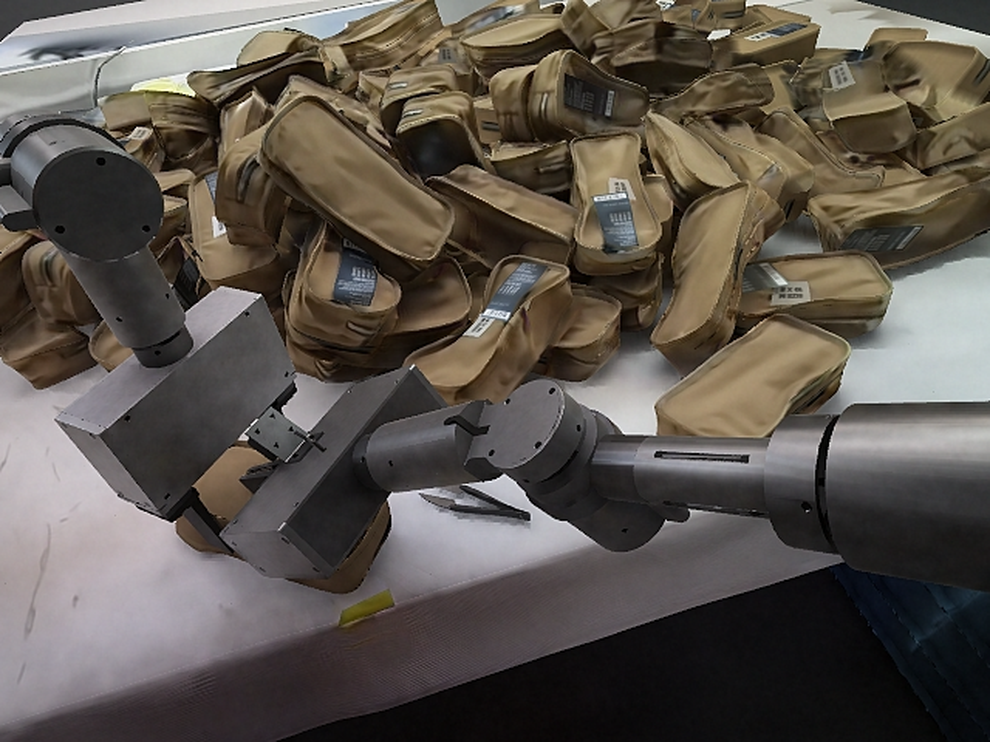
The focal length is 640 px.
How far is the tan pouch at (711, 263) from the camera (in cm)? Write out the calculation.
Physical span ≈ 20.2 cm
Endpoints: (667, 359), (751, 180)
Apparent span = √((751 - 667)² + (359 - 180)²) = 198 px
Distance from the camera = focal length × physical span / apparent span = 640 × 20.2 / 198 = 65.3 cm
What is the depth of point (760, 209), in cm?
64.2
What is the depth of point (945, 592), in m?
0.928
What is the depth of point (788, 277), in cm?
66.5
